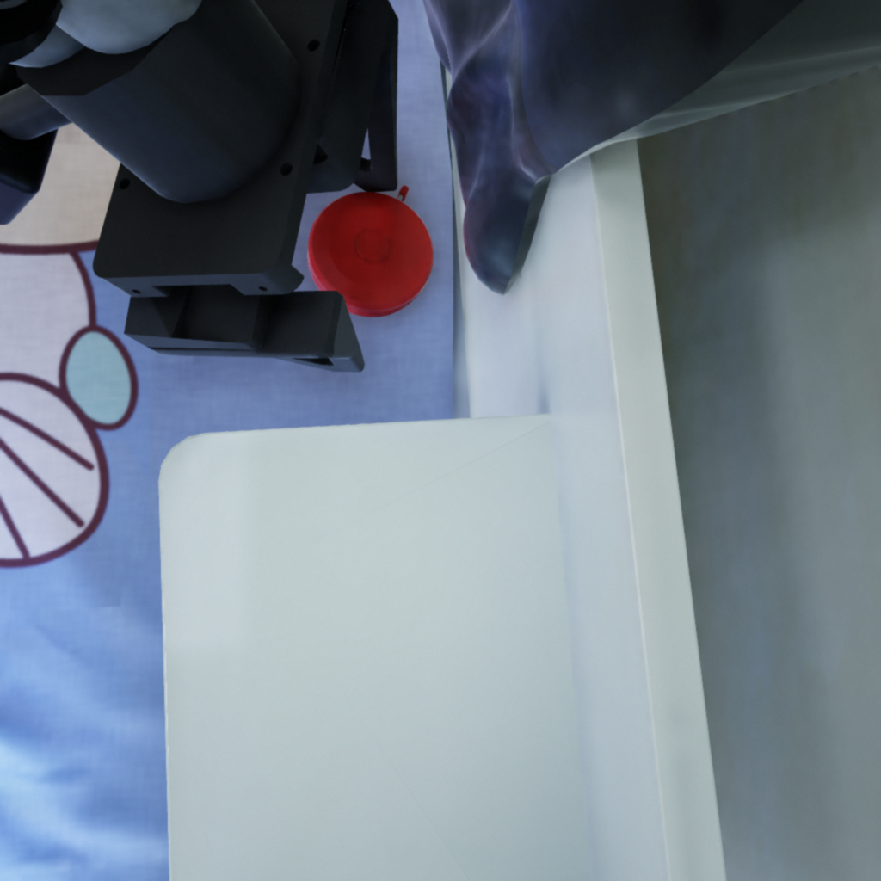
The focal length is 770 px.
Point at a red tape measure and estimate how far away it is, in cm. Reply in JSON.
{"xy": [371, 249], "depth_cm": 31.3}
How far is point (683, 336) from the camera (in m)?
0.315
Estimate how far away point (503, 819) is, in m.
0.181
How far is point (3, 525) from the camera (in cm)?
29.2
